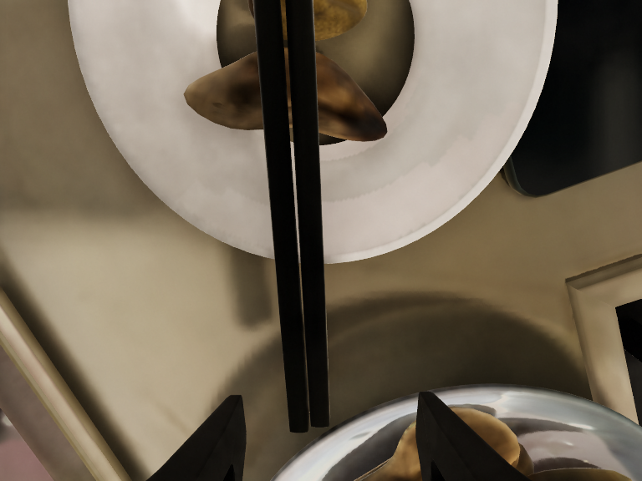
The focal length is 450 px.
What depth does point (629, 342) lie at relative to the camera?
0.764 metres

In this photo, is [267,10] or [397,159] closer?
[267,10]

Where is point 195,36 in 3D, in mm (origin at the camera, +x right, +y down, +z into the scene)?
(-38, -62, 135)

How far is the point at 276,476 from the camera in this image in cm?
15.2

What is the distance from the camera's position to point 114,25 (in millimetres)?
114

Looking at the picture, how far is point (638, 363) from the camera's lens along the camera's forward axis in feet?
2.667

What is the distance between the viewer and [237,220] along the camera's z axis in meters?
0.130

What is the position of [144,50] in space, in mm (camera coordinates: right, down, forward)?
(-49, -53, 125)

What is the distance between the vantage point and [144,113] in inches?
4.88

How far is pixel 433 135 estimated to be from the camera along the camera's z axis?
13.6 centimetres

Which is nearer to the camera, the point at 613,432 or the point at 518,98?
the point at 518,98

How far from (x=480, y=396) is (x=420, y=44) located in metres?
0.116

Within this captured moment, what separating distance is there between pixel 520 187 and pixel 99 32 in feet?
0.443

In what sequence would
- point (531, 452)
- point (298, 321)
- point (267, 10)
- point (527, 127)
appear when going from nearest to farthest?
point (267, 10) < point (298, 321) < point (527, 127) < point (531, 452)

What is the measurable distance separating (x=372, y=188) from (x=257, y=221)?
38 mm

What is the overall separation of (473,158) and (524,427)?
0.380 ft

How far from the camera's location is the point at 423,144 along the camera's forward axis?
137mm
